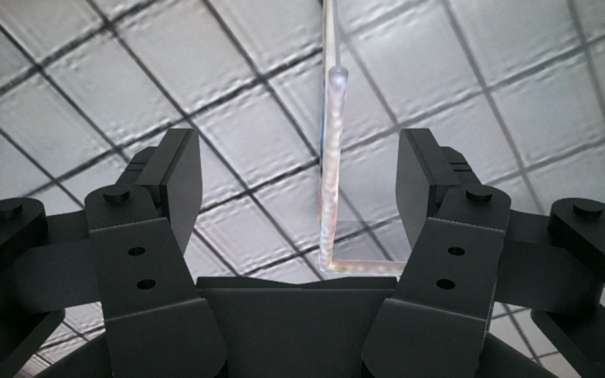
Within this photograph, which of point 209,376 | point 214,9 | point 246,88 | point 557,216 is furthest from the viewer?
point 246,88

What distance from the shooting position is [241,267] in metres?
0.321

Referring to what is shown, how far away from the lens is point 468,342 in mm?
67

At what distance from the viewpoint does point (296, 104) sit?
0.832 feet

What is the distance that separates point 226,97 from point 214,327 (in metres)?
0.193

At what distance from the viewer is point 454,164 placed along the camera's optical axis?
144 millimetres

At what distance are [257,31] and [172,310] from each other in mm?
178

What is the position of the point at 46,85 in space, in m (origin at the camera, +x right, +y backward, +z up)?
(-0.106, -0.253, 0.043)

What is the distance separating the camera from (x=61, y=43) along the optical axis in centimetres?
24.0

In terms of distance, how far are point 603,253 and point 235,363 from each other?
62 millimetres

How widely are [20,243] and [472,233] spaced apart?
2.97 inches

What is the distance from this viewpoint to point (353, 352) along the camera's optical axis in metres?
0.078

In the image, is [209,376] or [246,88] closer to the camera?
[209,376]

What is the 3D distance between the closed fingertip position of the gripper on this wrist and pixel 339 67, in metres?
0.030

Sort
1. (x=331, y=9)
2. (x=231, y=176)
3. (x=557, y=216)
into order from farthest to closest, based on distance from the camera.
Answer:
(x=231, y=176) > (x=331, y=9) > (x=557, y=216)

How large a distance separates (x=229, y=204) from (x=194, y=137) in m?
0.142

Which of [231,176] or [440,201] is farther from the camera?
[231,176]

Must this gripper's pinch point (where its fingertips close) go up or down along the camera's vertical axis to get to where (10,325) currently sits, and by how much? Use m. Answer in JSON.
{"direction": "down", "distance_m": 0.031}

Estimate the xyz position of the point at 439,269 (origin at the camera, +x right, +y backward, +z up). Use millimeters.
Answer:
(19, -84, -11)

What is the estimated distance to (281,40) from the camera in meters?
0.235

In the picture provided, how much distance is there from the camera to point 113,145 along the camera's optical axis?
0.892 ft

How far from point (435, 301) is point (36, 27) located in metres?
0.213

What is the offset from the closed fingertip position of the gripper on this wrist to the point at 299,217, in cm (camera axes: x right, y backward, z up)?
(0.0, -13.8, -1.9)

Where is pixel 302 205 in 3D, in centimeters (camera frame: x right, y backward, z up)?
(0.0, -29.1, -0.8)

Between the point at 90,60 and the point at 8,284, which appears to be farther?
the point at 90,60

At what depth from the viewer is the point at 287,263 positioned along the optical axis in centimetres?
31.7

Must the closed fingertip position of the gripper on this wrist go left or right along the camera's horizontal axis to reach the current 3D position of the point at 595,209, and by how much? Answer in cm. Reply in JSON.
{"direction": "right", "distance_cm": 5.3}
